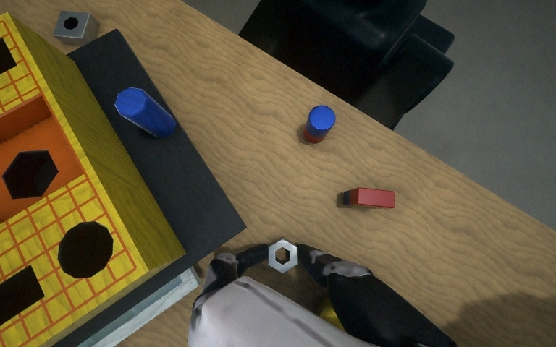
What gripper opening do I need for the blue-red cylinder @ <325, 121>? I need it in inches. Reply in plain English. The blue-red cylinder @ <325, 121> is roughly 0.8 inches across.
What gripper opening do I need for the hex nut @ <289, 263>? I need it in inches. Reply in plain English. The hex nut @ <289, 263> is roughly 0.8 inches across.
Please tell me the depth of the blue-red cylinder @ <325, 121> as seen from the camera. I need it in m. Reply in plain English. The camera sees the blue-red cylinder @ <325, 121> at a depth of 0.152 metres.
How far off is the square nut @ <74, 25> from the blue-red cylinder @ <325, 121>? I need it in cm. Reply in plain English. Going straight from the blue-red cylinder @ <325, 121> to the square nut @ <74, 25> covers 25.6 centimetres.
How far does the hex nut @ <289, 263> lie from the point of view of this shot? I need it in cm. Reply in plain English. In camera coordinates, the hex nut @ <289, 263> has a depth of 15.0 centimetres.
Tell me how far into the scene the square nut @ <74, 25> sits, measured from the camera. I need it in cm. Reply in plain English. The distance from the camera to the square nut @ <74, 25> is 19.6 centimetres.
